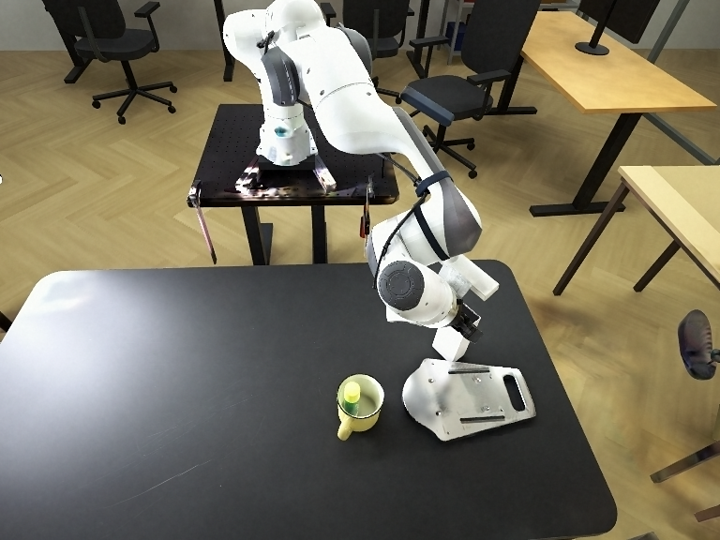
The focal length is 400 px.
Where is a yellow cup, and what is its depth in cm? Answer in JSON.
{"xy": [375, 395], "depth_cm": 84.8}
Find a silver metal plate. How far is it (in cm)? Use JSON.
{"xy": [434, 405], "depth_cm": 86.2}
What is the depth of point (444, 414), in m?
0.849
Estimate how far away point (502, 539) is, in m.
0.720
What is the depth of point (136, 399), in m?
0.860
